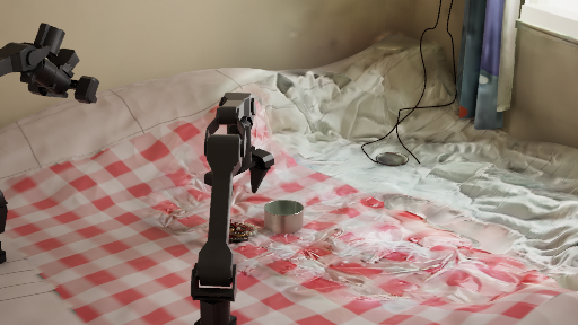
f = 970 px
In camera coordinates, the round silver disc seen at 390,161 has a depth of 2.85 metres.
The open metal tin seen at 286,219 sits 2.39 metres from the camera.
The distance between the camera and the spot at pixel 514,308 comes out to 1.89 metres.
The distance from the camera to the spot at pixel 25,67 is 2.19 metres.
